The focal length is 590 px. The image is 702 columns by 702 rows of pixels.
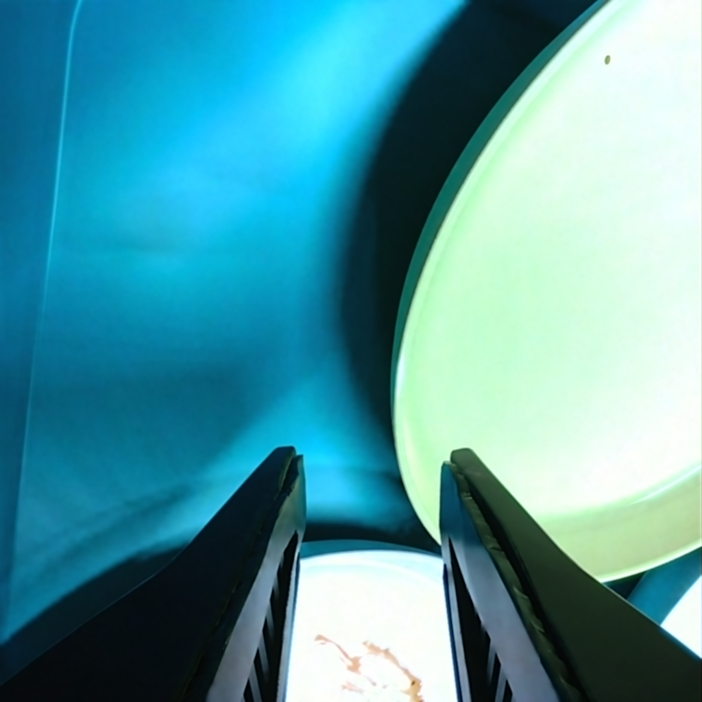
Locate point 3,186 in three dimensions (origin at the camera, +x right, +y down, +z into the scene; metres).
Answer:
(-0.060, -0.028, 0.102)

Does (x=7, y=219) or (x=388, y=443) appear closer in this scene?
(x=7, y=219)

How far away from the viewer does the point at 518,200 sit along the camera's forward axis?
13.4 centimetres

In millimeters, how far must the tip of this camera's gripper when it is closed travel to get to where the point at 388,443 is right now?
67

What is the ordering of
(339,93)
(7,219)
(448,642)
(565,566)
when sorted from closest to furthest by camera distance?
1. (565,566)
2. (7,219)
3. (339,93)
4. (448,642)

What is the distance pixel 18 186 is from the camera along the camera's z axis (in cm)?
10.5

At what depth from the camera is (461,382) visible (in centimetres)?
15.6

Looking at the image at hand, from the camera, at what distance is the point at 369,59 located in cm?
12.5

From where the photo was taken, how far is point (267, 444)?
151 mm

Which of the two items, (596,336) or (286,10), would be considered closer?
(286,10)

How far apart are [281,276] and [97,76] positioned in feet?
0.173

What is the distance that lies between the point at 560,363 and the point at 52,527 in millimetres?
136

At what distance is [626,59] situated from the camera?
0.126 m

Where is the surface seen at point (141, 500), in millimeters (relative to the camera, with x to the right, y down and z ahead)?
(-51, 37, 144)

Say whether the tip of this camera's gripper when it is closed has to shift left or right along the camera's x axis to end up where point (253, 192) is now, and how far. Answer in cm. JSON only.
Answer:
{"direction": "left", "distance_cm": 2.4}

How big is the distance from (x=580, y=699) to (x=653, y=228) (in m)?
0.136

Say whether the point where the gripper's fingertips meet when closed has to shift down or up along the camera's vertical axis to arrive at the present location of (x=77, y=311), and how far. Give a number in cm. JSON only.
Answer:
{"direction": "up", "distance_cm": 3.0}

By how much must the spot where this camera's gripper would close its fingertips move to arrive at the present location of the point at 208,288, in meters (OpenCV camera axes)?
(-0.035, -0.036, 0.032)

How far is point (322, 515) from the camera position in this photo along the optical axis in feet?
0.545

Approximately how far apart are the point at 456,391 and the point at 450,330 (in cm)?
2.0

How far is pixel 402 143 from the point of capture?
134mm

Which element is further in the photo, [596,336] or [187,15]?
[596,336]

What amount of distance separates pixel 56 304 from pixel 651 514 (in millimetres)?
199

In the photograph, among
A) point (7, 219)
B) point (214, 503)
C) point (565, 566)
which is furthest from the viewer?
point (214, 503)

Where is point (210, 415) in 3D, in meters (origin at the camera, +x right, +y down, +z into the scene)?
(-0.034, 0.015, 0.142)

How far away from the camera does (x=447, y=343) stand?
5.83 inches

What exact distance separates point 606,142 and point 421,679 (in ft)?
0.565
